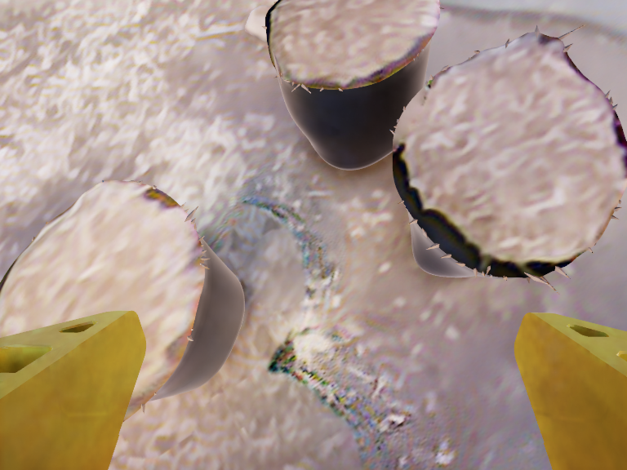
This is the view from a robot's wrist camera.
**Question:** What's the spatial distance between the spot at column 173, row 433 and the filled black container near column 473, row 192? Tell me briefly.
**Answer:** 8.9 in

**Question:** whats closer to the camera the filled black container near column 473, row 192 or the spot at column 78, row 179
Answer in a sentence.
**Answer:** It's the filled black container near column 473, row 192.

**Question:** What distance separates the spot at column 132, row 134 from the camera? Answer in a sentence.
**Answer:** It's about 12.1 in away.

